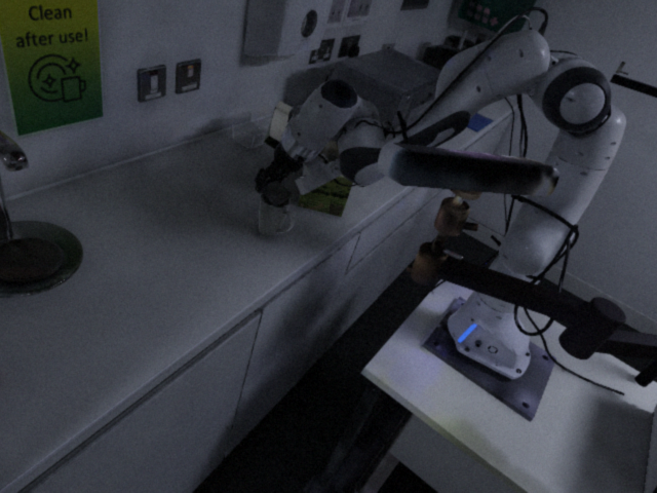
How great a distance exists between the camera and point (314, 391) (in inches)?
74.98

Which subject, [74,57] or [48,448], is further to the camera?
[74,57]

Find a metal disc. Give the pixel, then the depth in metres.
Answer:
(29, 252), 0.896 metres

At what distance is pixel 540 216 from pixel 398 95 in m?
0.695

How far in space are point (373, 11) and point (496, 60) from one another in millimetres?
1278

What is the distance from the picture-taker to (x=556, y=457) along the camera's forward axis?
106.0 cm

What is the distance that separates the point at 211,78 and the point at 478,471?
126.5 cm

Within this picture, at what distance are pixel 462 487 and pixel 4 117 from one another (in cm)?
133.6

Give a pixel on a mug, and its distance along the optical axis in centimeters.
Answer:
[275,220], 110.5 centimeters

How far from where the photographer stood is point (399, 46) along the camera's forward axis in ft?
7.634

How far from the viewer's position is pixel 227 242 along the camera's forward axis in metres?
1.095

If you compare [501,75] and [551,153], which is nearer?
[501,75]

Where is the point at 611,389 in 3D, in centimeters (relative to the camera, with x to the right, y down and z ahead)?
(74.5, 37.8, 124.9)

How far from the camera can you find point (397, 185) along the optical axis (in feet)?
5.046

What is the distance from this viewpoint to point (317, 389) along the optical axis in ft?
6.286

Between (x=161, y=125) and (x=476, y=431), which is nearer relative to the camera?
(x=476, y=431)

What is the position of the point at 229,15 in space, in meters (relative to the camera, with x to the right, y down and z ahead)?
(-0.276, -0.640, 1.274)

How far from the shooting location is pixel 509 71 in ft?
2.703

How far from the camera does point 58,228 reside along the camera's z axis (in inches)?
38.46
